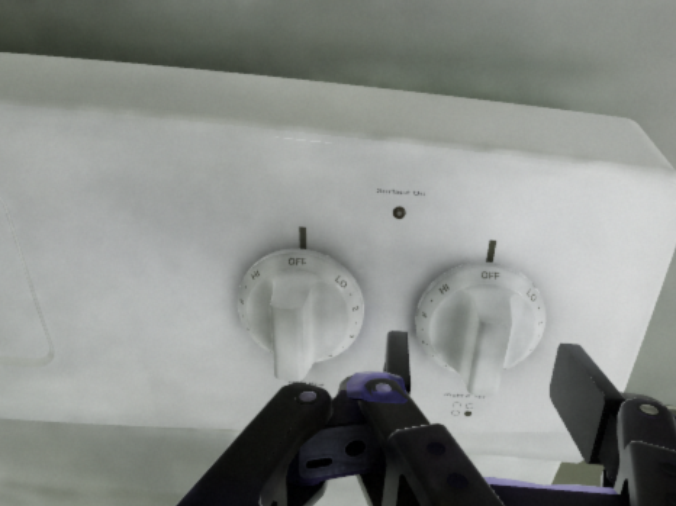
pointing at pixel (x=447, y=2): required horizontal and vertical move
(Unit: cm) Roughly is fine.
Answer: Adjust 1 cm left and 13 cm up.
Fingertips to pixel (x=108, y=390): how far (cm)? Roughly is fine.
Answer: I estimate 18 cm.
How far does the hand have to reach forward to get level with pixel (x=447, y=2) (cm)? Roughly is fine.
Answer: Around 10 cm to go.
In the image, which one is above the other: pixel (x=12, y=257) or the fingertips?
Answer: In the image, pixel (x=12, y=257) is above the fingertips.
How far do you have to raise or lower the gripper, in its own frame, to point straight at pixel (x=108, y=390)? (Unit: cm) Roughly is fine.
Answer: The gripper should go 5 cm down.
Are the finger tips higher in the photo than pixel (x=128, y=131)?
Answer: No.
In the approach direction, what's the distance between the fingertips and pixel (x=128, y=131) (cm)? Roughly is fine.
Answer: Roughly 3 cm ahead of the tips.
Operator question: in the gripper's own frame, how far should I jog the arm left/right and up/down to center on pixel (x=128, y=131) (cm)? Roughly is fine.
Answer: Go 13 cm left and 8 cm up.
